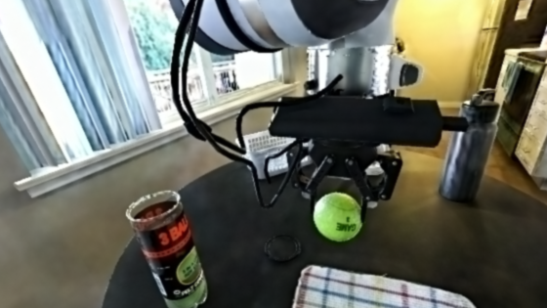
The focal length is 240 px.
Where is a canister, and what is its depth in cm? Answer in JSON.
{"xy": [156, 226], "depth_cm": 33.5}
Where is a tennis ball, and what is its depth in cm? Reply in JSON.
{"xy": [329, 210], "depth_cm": 32.3}
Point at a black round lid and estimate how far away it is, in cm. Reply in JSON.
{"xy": [280, 248], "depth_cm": 54.6}
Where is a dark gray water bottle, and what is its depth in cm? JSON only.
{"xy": [474, 146], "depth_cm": 56.2}
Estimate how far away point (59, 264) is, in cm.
80.5
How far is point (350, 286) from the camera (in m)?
0.44
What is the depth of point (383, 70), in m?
0.23
